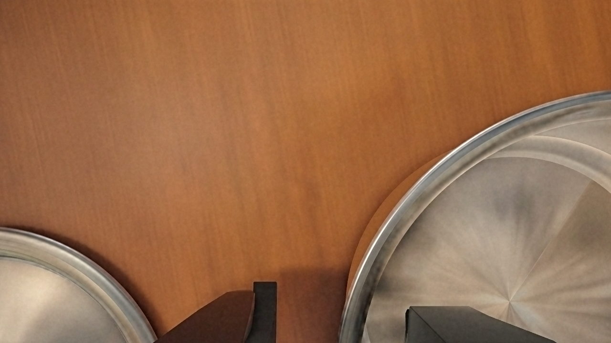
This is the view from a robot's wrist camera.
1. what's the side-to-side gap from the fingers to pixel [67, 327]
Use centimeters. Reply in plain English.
That's 7.1 centimeters left.
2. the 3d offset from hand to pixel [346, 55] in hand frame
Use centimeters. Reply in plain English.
Estimate: 0.4 centimeters right, 6.7 centimeters up and 0.9 centimeters forward.
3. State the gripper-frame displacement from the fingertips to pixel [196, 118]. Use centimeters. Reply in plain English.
3.7 centimeters left, 5.1 centimeters up and 1.0 centimeters forward to get there.
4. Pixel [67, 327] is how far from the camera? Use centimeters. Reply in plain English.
Maybe 7.4 centimeters.
